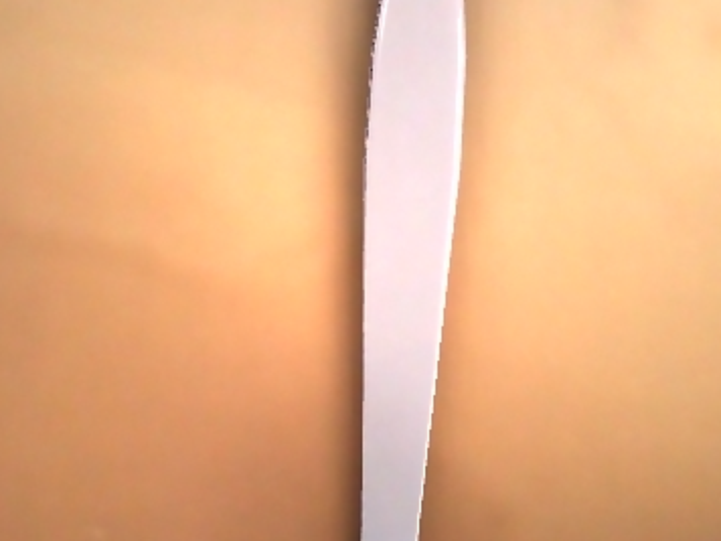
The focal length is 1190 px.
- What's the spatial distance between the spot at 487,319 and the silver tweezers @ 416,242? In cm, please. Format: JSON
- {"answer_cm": 1.4}
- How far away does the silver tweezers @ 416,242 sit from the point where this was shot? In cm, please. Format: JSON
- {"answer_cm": 13.0}
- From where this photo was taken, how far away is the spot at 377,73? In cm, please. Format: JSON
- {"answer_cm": 12.7}
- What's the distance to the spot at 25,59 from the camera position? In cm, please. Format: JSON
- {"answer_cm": 13.3}
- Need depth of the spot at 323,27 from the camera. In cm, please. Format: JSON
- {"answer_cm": 13.4}
